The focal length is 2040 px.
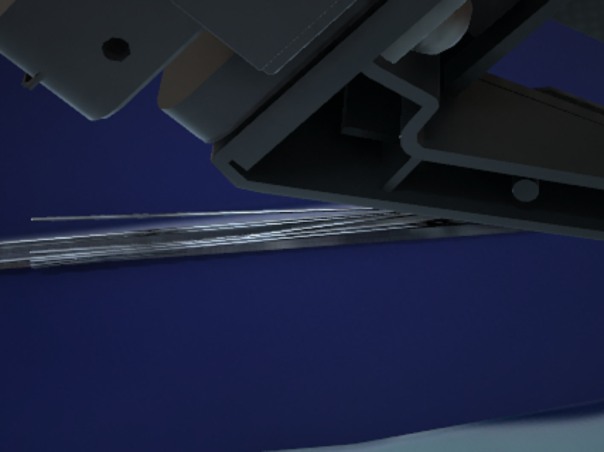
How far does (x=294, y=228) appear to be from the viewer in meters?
0.426

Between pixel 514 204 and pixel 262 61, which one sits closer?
pixel 262 61

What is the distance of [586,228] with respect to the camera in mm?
209

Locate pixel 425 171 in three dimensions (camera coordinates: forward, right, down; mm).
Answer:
(205, 12, -5)

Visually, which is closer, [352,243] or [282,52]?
[282,52]

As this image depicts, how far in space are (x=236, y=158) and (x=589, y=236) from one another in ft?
0.134

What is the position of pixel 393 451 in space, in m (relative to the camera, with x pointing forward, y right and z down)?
(0.381, 0.017, 0.042)

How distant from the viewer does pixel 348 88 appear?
0.665 feet

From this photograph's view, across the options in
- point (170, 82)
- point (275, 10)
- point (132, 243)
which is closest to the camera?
point (275, 10)

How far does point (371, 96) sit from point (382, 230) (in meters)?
0.221

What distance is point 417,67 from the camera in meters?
0.189

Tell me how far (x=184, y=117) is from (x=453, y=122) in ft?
0.090

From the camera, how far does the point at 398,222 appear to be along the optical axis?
42.3 cm

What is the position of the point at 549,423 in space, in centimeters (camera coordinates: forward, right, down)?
(38.6, 4.7, 3.7)

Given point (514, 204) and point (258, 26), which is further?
point (514, 204)

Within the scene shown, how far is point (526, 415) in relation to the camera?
1.270ft

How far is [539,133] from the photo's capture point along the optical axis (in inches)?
8.03

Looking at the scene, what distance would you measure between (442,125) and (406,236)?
22.7cm

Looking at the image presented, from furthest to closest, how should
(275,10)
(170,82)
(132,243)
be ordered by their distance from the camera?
(132,243), (170,82), (275,10)

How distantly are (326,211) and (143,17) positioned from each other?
25.9cm

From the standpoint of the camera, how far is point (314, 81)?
18.5 centimetres

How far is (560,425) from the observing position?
385 millimetres
